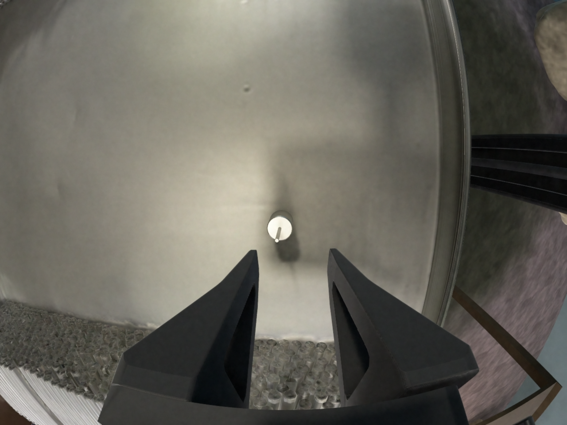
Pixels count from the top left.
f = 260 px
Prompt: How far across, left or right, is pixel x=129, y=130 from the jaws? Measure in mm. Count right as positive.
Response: -128

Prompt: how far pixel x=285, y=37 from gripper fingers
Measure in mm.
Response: 152

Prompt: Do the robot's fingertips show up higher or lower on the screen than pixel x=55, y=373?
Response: higher

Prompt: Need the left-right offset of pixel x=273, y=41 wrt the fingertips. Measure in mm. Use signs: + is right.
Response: -13

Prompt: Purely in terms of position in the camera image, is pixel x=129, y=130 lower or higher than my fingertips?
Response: higher

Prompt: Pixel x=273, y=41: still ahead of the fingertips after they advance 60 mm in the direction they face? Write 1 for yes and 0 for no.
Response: 1

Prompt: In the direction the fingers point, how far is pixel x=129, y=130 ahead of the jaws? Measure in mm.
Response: 96

